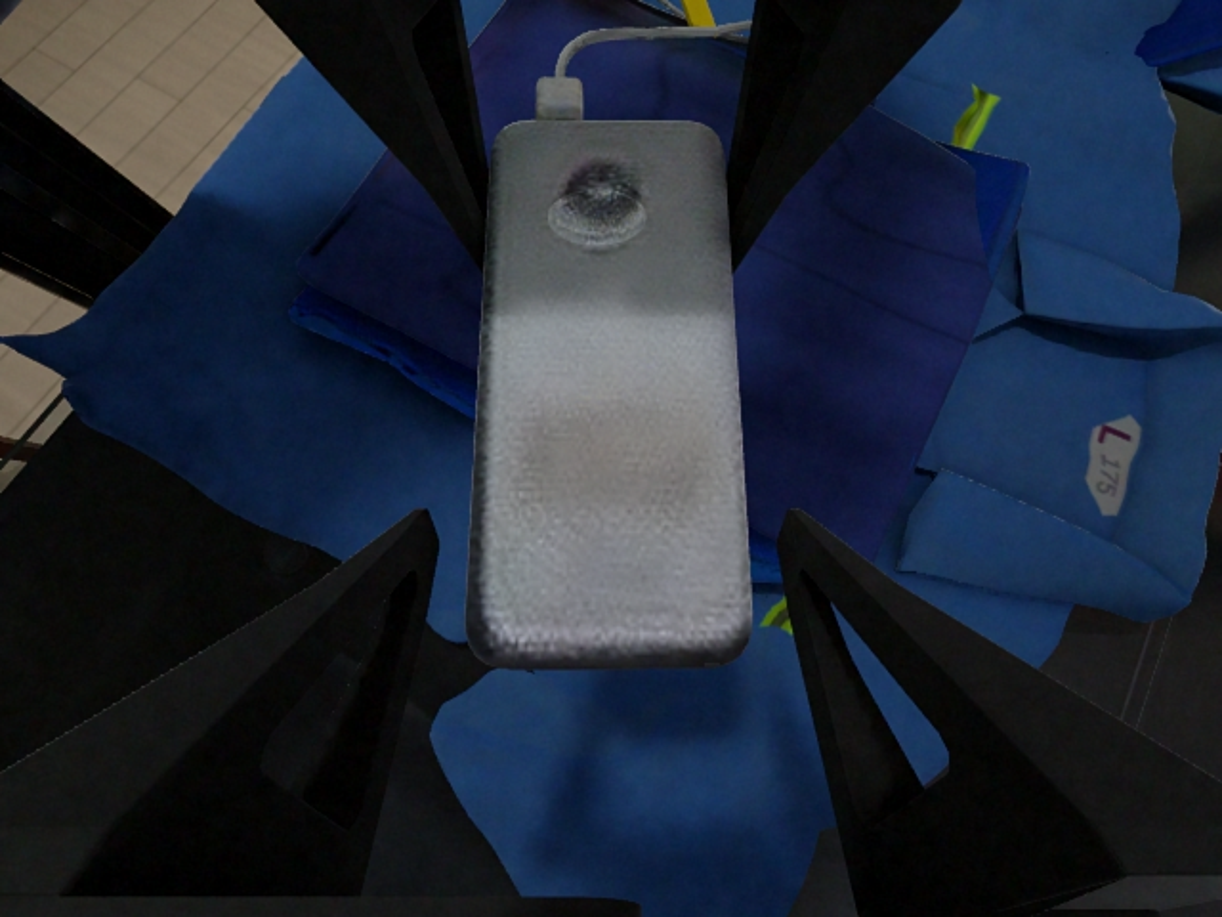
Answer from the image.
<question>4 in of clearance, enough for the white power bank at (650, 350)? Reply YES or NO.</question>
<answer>YES</answer>
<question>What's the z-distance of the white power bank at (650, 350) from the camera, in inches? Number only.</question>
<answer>4.9</answer>
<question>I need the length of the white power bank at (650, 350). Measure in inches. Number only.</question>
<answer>6.0</answer>
